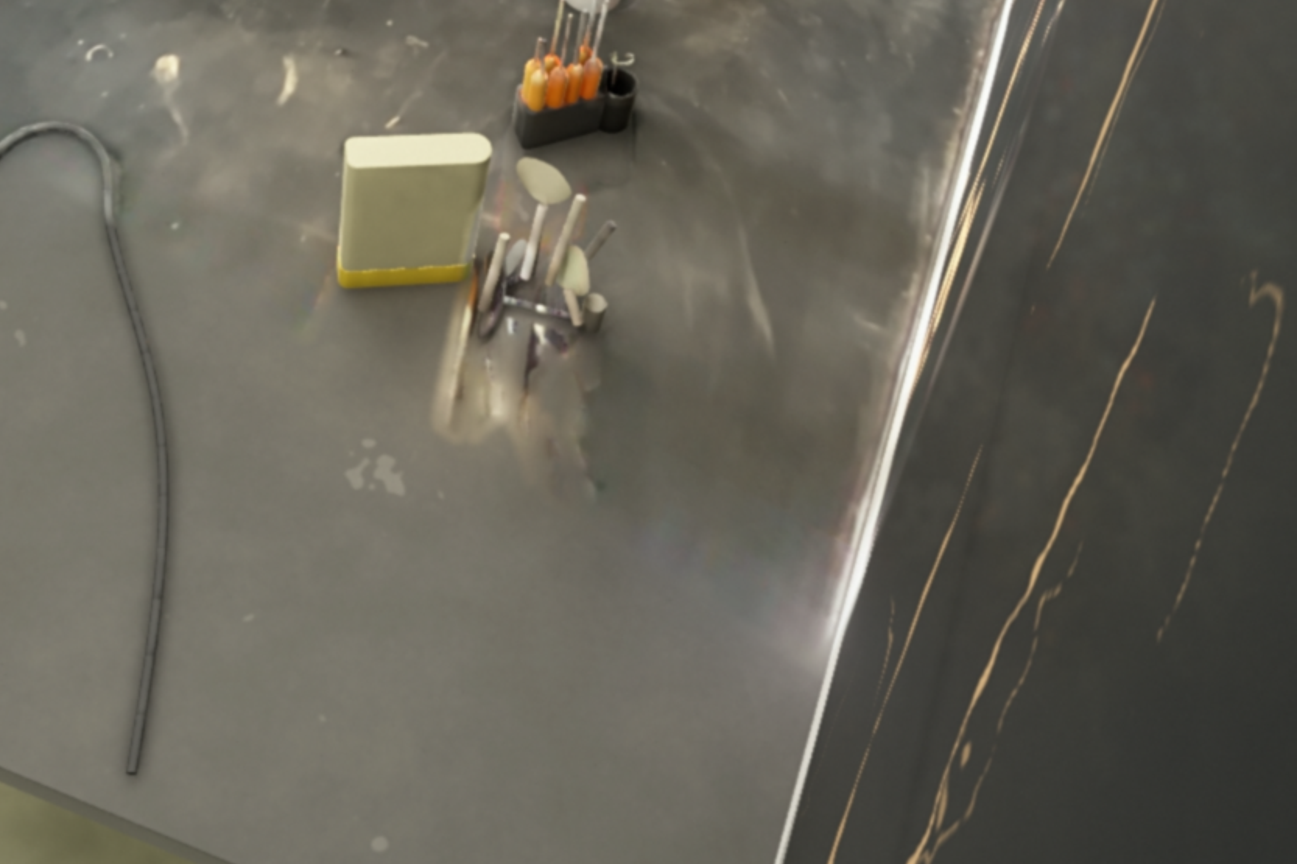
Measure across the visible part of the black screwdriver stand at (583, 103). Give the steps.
Physical span ≈ 9.4 cm
Opposite edges: (512, 117), (636, 94)
Apparent span = √((636 - 512)² + (117 - 94)²) = 126 px
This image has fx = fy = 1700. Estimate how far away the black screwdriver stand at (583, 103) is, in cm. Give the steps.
Depth = focal length × physical span / apparent span = 1700 × 9.4 / 126 = 126.8 cm
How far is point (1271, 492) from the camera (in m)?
0.437
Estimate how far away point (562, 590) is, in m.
1.070
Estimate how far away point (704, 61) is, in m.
1.354
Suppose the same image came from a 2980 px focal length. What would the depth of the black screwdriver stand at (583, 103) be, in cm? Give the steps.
Depth = focal length × physical span / apparent span = 2980 × 9.4 / 126 = 222.3 cm
